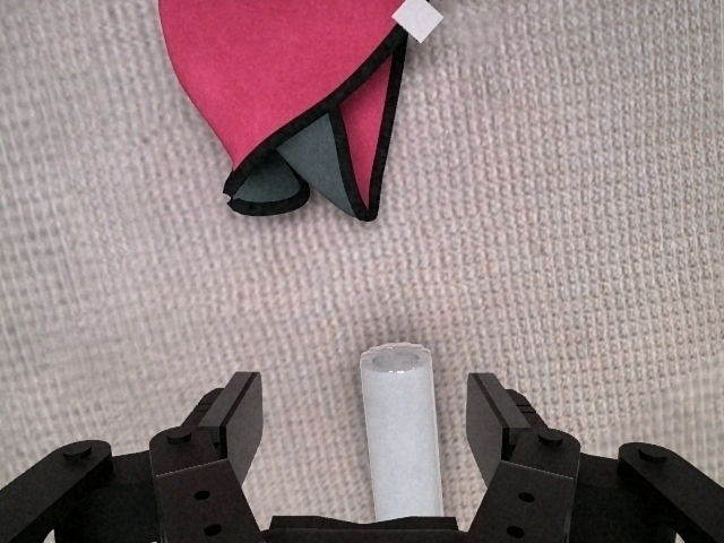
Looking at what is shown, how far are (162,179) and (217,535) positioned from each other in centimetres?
28.6

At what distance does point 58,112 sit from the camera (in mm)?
309

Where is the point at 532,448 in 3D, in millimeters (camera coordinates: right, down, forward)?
(35, 36, 103)

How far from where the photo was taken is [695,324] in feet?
1.126

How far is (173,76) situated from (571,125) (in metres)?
0.250

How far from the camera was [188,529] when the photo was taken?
7.1 cm

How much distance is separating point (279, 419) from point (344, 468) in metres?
0.059

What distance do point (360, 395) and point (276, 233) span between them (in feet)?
0.409

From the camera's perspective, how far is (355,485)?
35.7 cm

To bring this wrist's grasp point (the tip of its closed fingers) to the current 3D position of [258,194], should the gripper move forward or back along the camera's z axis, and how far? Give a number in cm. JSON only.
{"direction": "forward", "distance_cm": 13.8}

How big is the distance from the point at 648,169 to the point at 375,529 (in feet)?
1.062

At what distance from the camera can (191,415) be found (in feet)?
0.420

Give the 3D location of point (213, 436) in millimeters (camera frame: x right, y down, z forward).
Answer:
(-34, 38, 115)

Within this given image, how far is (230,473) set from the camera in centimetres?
8.5

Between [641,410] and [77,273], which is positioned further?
[641,410]

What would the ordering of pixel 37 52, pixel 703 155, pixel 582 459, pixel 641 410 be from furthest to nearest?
pixel 641 410
pixel 703 155
pixel 37 52
pixel 582 459

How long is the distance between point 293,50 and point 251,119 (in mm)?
42

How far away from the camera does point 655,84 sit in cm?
31.5

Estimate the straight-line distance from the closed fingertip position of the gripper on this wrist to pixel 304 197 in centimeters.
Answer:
17.9

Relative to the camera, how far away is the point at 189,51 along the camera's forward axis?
0.257m

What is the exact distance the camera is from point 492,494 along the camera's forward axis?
7.9cm

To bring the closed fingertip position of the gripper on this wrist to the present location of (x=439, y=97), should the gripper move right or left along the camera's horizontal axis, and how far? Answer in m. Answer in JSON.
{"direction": "right", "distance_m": 0.048}

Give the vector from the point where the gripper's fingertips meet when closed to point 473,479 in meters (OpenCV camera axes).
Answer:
(0.079, 0.109, 0.209)

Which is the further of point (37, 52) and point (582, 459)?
point (37, 52)

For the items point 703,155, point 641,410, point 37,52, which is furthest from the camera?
point 641,410

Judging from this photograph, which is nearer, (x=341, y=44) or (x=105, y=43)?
(x=341, y=44)

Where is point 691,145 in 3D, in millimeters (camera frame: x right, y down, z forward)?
(212, -81, 323)
